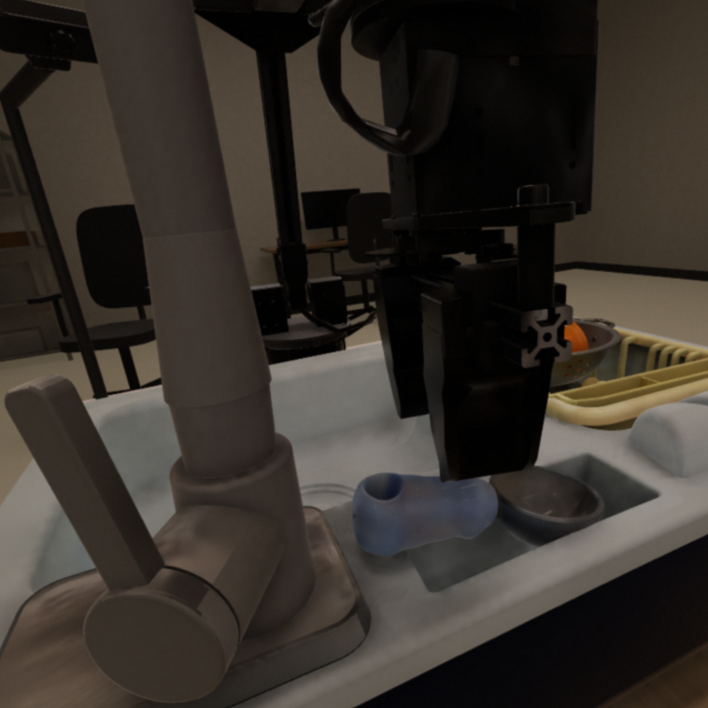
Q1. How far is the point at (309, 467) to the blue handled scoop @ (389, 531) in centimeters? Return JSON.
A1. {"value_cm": 20.1}

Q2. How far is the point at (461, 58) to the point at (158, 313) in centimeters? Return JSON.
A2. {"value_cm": 8.4}

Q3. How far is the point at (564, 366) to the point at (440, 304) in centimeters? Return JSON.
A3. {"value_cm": 20.9}

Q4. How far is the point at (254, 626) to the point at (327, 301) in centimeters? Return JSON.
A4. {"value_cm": 40.0}

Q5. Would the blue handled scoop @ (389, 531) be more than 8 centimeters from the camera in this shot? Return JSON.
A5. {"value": true}

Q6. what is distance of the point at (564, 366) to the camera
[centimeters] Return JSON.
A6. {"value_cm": 26.9}

